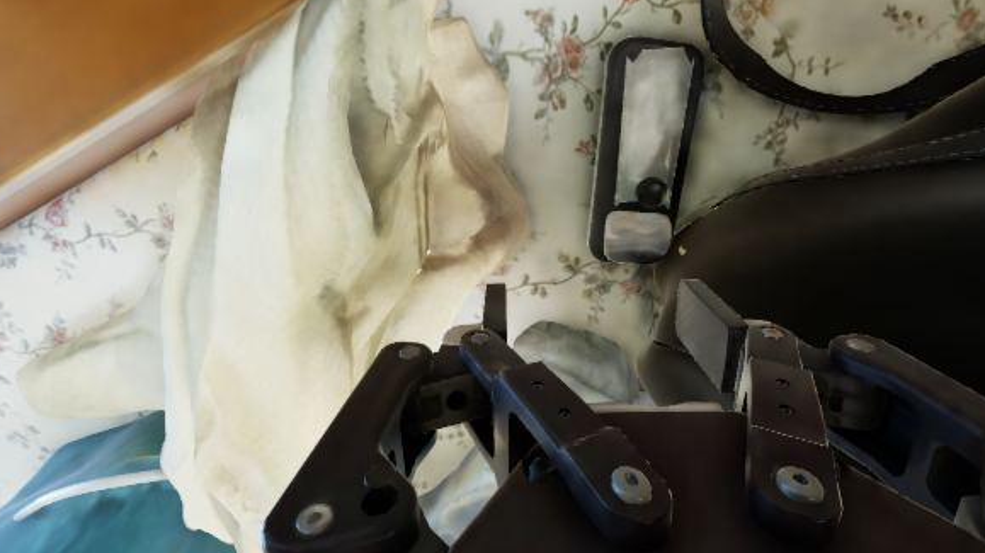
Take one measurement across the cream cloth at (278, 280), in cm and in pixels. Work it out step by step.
Actual size ≈ 26.1 cm
Opposite edges: (165, 432), (469, 27)
Size in pixels = √((469 - 165)² + (432 - 27)²) = 506 px
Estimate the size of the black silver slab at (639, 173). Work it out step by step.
Actual size ≈ 13.9 cm
Opposite edges: (627, 263), (659, 39)
Size in pixels = √((659 - 627)² + (263 - 39)²) = 226 px
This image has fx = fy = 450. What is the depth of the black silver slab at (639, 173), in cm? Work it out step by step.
Depth = focal length × actual size / size in pixels = 450 × 13.9 / 226 = 27.7 cm
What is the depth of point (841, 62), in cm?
26.9
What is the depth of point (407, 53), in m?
0.149
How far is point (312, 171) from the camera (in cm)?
14.3
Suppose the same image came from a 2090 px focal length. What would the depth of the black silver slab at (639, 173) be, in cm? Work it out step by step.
Depth = focal length × actual size / size in pixels = 2090 × 13.9 / 226 = 128.5 cm
